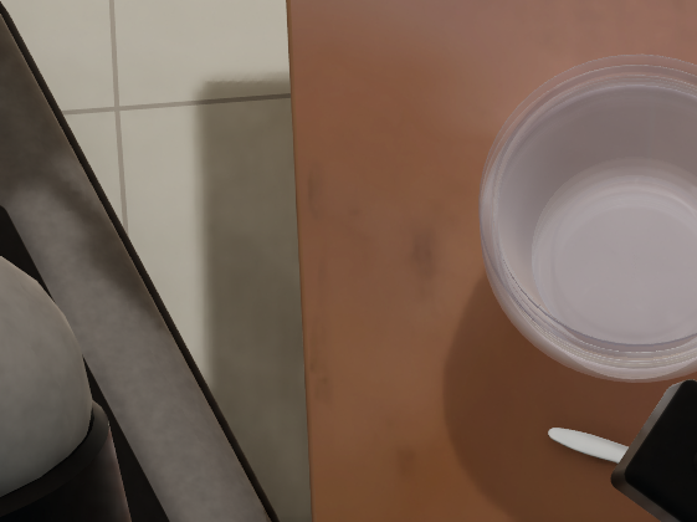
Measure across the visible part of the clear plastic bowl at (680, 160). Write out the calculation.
True size ≈ 11.7 cm
Edge pixels: (637, 54), (637, 357)
Size in pixels = 357 − 54 = 303 px
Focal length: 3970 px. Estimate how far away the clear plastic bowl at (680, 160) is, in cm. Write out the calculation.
Depth = focal length × true size / size in pixels = 3970 × 11.7 / 303 = 153.3 cm
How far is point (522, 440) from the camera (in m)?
1.532
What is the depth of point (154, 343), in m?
1.647
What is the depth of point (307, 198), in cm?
156.2
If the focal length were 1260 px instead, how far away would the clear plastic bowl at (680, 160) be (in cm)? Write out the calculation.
Depth = focal length × true size / size in pixels = 1260 × 11.7 / 303 = 48.7 cm
